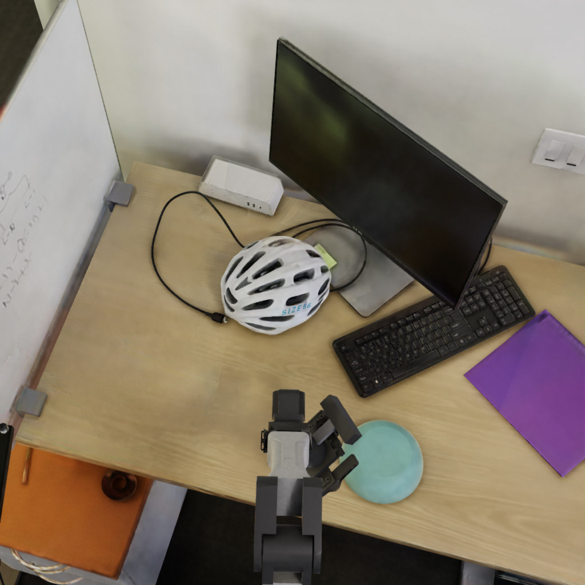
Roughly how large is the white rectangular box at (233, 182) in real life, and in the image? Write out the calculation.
Physical size ≈ 18.9 cm
Edge pixels: (204, 173), (280, 197)
Size in the image = √((280 - 204)² + (197 - 173)²) = 80 px
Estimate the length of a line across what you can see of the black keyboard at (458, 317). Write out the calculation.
Physical size ≈ 44.6 cm
Edge pixels: (345, 371), (520, 288)
Size in the image = √((520 - 345)² + (371 - 288)²) = 194 px
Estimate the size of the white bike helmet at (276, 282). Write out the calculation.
Physical size ≈ 22.3 cm
Edge pixels: (252, 330), (299, 240)
Size in the image = √((299 - 252)² + (330 - 240)²) = 102 px
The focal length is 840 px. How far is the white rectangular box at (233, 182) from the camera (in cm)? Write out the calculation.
Distance from the camera = focal length × physical size / size in the image = 840 × 18.9 / 80 = 198.4 cm
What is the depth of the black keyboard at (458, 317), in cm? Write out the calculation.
Distance from the camera = focal length × physical size / size in the image = 840 × 44.6 / 194 = 193.1 cm
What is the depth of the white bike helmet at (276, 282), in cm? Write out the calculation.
Distance from the camera = focal length × physical size / size in the image = 840 × 22.3 / 102 = 183.6 cm
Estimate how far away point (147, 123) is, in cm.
202.9
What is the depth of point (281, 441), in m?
1.28
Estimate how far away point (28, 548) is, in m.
1.82
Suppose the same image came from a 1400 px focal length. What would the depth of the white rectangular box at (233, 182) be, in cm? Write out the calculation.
Distance from the camera = focal length × physical size / size in the image = 1400 × 18.9 / 80 = 330.7 cm
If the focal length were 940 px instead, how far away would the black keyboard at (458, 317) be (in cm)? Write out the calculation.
Distance from the camera = focal length × physical size / size in the image = 940 × 44.6 / 194 = 216.1 cm
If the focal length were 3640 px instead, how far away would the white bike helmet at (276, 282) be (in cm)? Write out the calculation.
Distance from the camera = focal length × physical size / size in the image = 3640 × 22.3 / 102 = 795.8 cm
